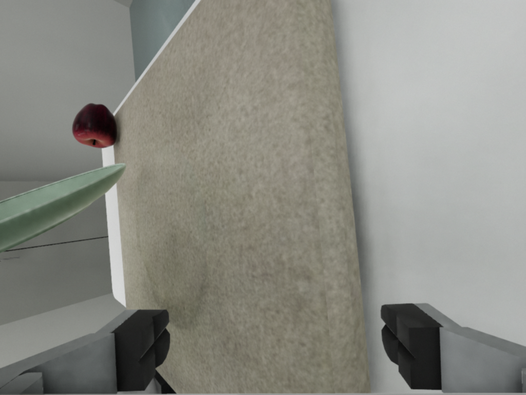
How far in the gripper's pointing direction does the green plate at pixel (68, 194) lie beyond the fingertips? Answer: around 1.9 inches
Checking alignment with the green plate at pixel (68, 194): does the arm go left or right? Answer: left
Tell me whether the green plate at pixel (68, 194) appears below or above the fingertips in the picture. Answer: above
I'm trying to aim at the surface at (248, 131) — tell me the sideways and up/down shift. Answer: left 0.8 inches; up 3.8 inches
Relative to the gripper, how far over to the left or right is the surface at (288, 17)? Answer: right 0.4 inches
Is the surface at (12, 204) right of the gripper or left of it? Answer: left
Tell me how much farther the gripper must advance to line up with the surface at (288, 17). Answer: around 2.8 inches
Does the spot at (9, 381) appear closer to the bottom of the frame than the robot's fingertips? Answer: yes
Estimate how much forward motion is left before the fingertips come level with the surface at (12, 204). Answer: around 5.3 inches
